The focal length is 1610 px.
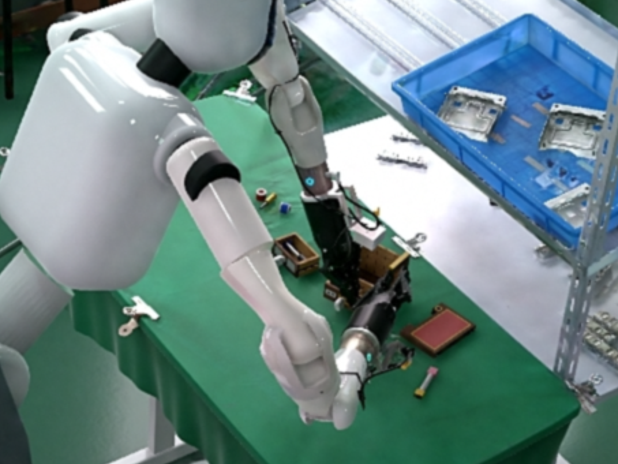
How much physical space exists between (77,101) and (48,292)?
34.9 cm

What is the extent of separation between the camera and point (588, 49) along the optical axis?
3320 millimetres

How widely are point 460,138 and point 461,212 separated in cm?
58.4

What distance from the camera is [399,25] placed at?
3.43 meters

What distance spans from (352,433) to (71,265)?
616mm

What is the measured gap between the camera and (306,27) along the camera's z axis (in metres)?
3.45

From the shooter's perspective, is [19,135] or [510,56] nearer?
[19,135]

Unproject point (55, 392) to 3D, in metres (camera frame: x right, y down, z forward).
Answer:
(-0.657, 0.415, 4.158)

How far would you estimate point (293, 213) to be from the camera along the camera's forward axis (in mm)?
3360

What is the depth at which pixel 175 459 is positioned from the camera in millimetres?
3998

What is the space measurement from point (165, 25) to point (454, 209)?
1.19 metres

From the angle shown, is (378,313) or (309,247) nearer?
(378,313)

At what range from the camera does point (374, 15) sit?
345.9cm

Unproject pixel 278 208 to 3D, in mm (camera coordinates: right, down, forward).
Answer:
(-63, -50, 3370)

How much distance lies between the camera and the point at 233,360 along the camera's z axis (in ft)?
9.82

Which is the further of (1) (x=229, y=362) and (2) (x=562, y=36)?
(2) (x=562, y=36)

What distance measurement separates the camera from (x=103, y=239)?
2.59 m
